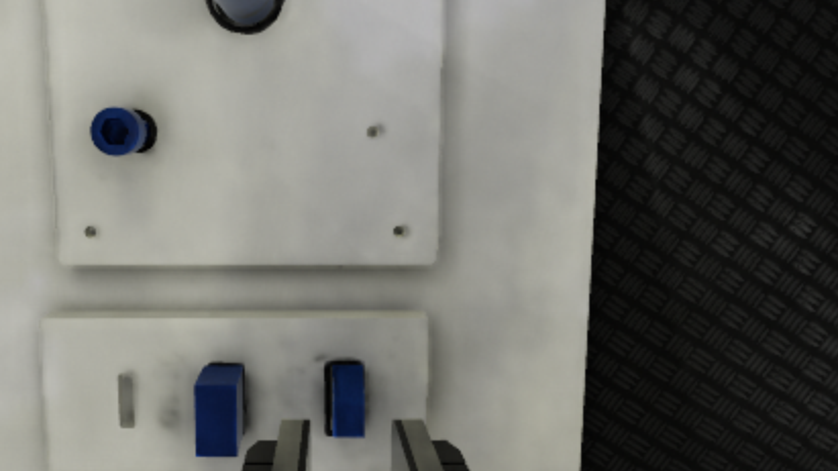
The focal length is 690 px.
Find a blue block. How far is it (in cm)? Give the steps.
Position in the image: (349, 400)
Opposite edges: (348, 365), (348, 438)
Apparent size = 438 − 365 = 73 px
Physical size ≈ 2.1 cm
Distance = focal length × physical size ÷ apparent size = 690 × 2.1 ÷ 73 = 19.8 cm
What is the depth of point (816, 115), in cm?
21.1
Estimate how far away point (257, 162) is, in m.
0.199
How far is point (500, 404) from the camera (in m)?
0.218
